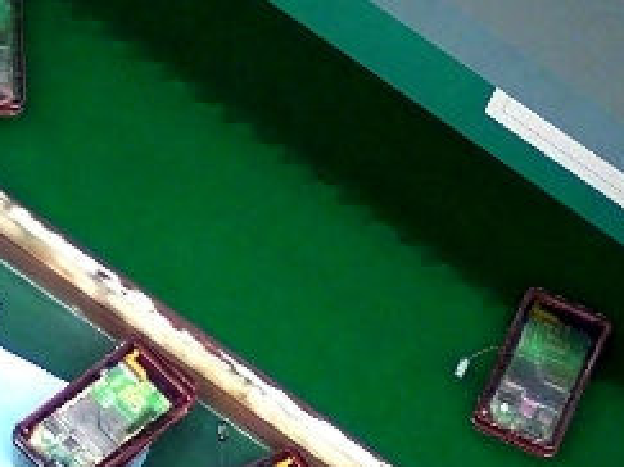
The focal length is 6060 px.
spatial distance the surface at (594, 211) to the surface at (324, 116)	1.9 ft
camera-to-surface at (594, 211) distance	10.9 ft
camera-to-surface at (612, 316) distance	12.6 ft
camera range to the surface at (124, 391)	12.1 ft
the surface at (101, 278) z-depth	12.4 ft
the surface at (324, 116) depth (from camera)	12.7 ft
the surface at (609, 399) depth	12.5 ft
